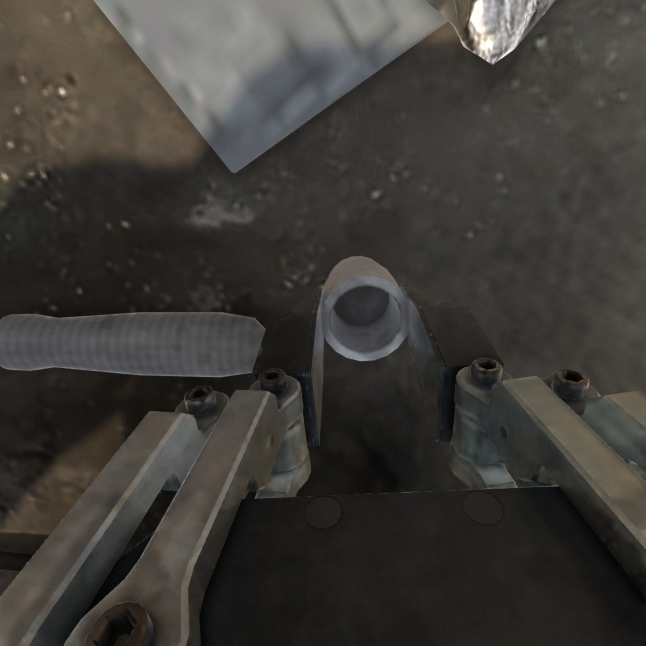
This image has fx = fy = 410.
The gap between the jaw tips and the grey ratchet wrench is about 4.7 inches.
